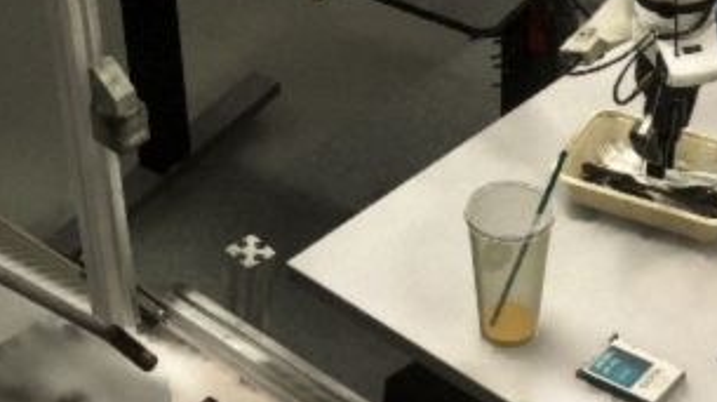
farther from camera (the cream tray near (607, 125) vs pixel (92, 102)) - the cream tray near (607, 125)
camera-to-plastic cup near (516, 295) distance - 2.39 m
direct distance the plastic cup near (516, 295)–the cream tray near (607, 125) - 0.38 m
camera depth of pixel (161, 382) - 2.43 m
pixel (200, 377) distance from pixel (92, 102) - 0.36 m
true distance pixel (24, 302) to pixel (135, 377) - 0.19 m
